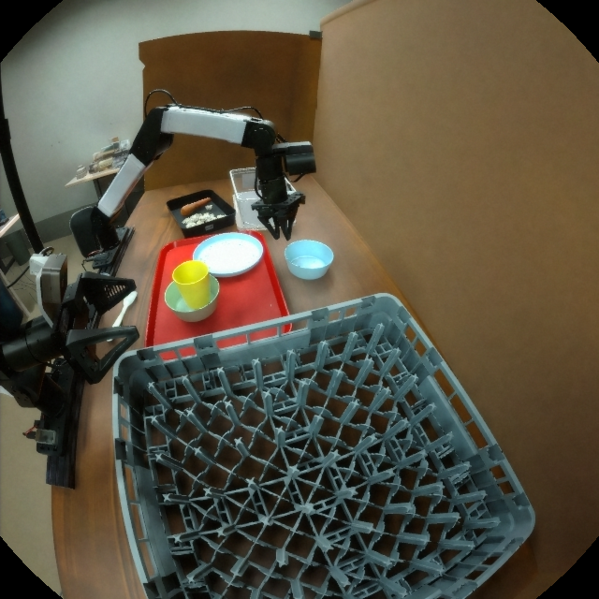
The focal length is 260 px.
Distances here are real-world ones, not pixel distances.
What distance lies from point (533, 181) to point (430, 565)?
0.534 metres

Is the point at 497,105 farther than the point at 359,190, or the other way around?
the point at 359,190

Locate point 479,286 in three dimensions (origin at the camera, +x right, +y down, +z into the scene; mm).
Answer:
(317, -22, 388)

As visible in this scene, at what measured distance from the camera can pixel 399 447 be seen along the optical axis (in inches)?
13.55

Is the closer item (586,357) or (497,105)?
(586,357)

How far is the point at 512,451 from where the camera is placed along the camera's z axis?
0.298 metres

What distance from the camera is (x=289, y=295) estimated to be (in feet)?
1.953

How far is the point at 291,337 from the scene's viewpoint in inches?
17.10

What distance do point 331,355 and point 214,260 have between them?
0.393m

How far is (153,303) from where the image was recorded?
52.7 cm

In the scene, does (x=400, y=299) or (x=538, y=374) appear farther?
(x=400, y=299)

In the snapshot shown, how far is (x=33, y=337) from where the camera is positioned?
7.61 inches

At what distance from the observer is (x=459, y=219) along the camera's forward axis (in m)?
0.411

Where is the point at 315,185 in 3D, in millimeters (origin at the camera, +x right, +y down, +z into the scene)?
(73, -506, 1094)

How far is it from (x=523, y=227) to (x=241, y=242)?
0.665 meters

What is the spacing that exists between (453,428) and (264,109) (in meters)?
1.264

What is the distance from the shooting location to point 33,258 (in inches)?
7.14
